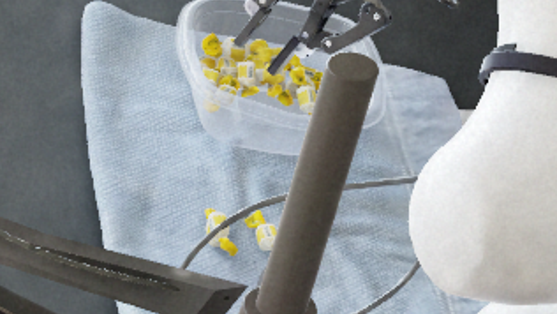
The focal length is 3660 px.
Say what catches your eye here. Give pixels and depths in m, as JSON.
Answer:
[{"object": "sweet", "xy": [233, 53], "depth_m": 3.071}]

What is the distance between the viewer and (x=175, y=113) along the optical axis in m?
3.008

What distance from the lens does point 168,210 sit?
2.900 meters

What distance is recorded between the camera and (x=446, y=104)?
123.26 inches

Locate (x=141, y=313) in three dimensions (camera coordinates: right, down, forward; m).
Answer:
(-0.103, 0.118, 2.763)

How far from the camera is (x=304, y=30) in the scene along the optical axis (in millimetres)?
2953

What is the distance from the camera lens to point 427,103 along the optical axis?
3125mm

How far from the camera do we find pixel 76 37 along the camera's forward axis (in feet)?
10.094

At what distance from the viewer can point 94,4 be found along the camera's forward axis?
3091 millimetres

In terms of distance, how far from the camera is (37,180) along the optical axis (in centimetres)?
289.6

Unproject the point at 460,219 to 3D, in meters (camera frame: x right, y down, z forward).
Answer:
(0.112, 0.038, 2.243)
